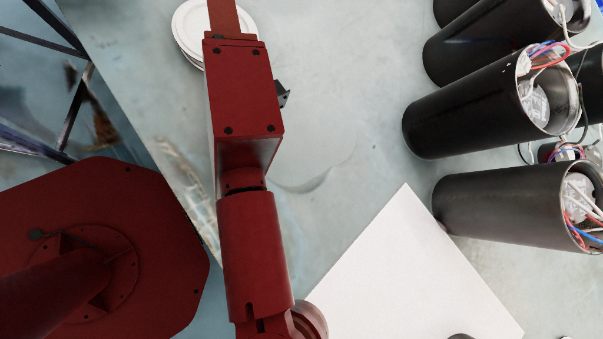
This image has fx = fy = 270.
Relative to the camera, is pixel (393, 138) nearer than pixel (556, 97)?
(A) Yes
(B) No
(B)
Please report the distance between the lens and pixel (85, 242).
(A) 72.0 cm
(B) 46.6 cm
(A)
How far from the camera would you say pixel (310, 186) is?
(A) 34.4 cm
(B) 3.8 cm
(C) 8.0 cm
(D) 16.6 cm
(A)
